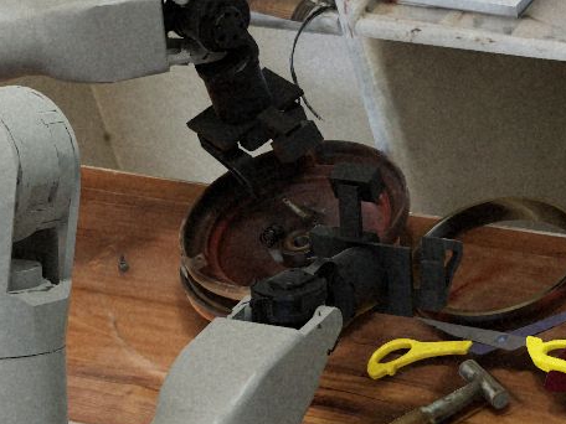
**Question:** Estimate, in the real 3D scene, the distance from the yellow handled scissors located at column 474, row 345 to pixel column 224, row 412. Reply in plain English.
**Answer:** Taking depth into account, the yellow handled scissors located at column 474, row 345 and pixel column 224, row 412 are 1.4 ft apart.

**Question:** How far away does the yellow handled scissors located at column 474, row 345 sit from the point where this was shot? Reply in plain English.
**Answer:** From where the picture was taken, the yellow handled scissors located at column 474, row 345 is about 9.9 ft away.

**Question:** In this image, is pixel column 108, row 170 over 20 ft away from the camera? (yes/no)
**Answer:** no

